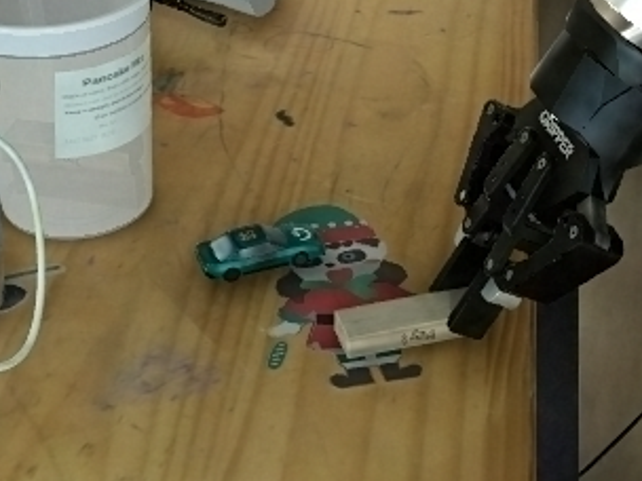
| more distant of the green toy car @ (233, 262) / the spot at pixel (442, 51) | the spot at pixel (442, 51) |
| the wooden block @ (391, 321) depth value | 68.9 centimetres |
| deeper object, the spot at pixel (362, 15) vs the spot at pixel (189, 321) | the spot at pixel (362, 15) |
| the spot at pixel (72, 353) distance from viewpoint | 69.9 centimetres |
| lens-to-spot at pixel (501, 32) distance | 99.3 centimetres |
